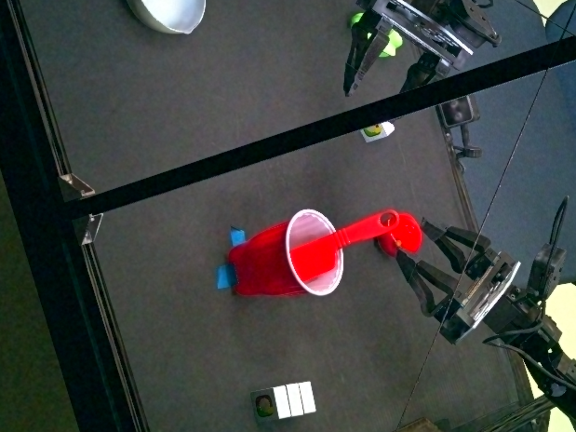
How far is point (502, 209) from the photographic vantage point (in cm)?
275.4

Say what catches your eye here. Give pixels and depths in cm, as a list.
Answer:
- red plastic cup [257, 276]: 193.7 cm
- white block [306, 390]: 198.1 cm

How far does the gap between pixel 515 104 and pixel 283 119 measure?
83.5cm

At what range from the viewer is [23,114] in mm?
1794

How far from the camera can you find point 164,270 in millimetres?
1900

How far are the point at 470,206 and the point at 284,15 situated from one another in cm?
42.2

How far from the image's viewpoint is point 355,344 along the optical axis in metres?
2.127

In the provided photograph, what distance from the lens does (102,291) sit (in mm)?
1798

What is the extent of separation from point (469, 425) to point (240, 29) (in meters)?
0.620

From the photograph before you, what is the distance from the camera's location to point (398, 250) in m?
1.877

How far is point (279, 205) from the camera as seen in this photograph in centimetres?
207.5

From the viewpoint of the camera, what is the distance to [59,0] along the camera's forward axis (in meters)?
1.868

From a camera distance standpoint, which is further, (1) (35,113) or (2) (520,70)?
(1) (35,113)

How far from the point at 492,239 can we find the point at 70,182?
42.76 inches

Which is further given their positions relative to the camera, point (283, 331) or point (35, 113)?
point (283, 331)

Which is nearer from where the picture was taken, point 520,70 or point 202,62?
point 520,70

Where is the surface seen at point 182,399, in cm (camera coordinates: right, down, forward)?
(-11.6, 20.3, 187.7)

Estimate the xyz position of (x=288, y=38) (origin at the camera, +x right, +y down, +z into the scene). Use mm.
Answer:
(1, -226, 2160)
